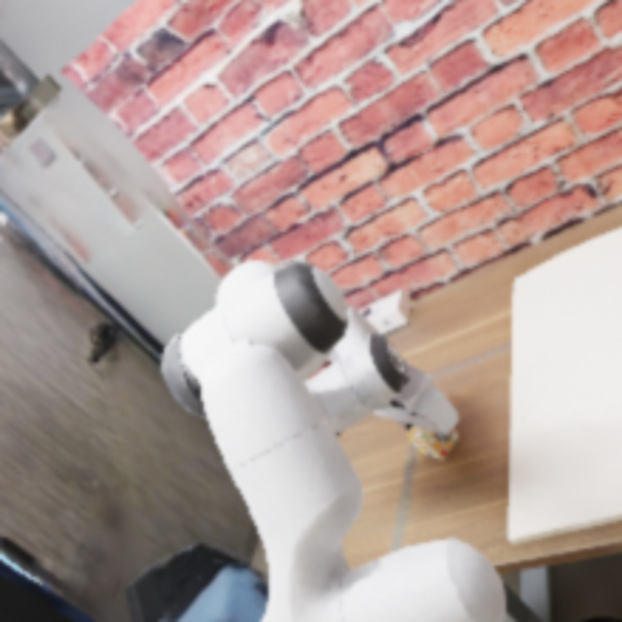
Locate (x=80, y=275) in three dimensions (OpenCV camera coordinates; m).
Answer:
(-0.847, -0.127, 2.931)

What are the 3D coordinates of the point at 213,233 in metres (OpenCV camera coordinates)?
(-0.228, -0.170, 1.868)

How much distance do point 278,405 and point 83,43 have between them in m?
1.93

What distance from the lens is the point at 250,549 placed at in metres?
3.09

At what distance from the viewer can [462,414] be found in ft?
4.88

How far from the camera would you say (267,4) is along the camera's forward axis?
5.098 feet

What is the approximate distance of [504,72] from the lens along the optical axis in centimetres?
152.4

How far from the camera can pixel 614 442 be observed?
121.8cm

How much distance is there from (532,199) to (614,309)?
0.33 m

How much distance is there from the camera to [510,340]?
1.55m

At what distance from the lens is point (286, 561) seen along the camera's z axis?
753 millimetres

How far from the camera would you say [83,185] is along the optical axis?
2699 millimetres

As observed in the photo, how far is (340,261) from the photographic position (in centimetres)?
185.1

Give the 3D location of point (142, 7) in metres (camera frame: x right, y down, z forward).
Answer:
(-0.321, -0.555, 1.569)
